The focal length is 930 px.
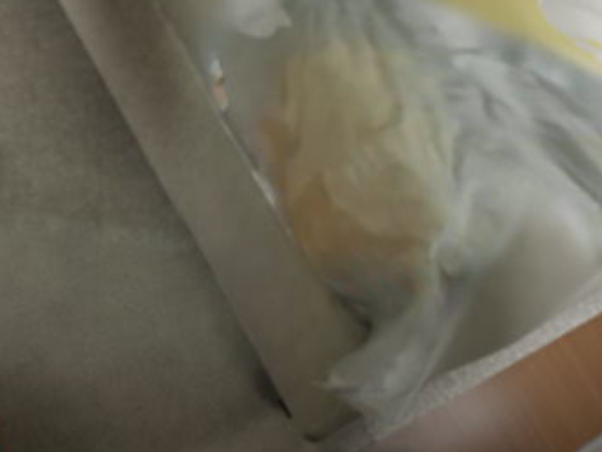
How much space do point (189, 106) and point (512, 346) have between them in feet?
3.220

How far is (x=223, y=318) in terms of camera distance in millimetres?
1926

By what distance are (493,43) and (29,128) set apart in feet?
3.152

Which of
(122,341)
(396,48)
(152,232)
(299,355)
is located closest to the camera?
(396,48)

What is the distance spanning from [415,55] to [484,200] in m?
0.293

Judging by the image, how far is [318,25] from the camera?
5.023 ft

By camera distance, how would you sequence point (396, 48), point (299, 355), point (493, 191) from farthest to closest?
point (299, 355), point (396, 48), point (493, 191)

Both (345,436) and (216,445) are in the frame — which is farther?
(345,436)

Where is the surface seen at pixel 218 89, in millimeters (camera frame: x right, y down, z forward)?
(-148, -244, 1659)

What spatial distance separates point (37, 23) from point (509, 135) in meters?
1.109

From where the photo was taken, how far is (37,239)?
6.042 feet

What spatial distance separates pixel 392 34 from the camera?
155.6 centimetres

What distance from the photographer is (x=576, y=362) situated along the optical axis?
2263mm

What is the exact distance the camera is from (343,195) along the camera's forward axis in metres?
1.504

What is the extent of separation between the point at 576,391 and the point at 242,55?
1188 mm

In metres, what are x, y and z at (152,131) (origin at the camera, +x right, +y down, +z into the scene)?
(-0.297, -0.189, 1.867)

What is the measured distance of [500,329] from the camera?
1584mm

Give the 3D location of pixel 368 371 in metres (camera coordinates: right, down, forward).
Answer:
(0.108, 0.234, 1.506)

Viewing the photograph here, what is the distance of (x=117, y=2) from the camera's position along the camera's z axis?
182.2 cm

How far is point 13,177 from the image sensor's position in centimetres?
188.0

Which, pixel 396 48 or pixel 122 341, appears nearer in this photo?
pixel 396 48

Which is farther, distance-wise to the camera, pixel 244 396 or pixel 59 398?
pixel 244 396

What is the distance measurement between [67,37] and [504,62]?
994mm
